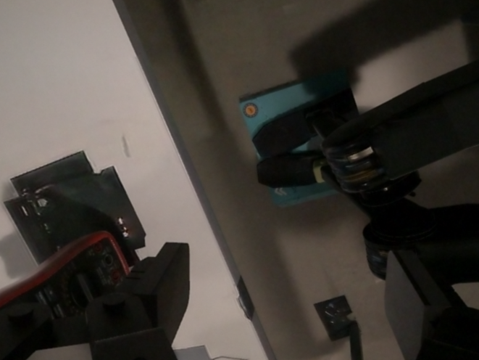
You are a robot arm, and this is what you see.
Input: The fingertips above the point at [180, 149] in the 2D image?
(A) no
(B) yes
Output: (A) no
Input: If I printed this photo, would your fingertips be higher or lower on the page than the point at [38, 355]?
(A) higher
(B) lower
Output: (A) higher
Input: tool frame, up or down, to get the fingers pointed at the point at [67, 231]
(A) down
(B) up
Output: (A) down
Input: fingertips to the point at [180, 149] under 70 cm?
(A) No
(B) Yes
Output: (B) Yes
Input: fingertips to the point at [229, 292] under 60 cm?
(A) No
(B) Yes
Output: (B) Yes
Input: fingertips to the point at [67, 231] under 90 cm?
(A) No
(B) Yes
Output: (B) Yes
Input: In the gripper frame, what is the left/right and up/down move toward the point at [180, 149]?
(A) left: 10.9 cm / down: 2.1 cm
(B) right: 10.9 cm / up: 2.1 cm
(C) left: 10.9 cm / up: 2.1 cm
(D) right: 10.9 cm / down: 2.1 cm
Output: (A) left: 10.9 cm / down: 2.1 cm
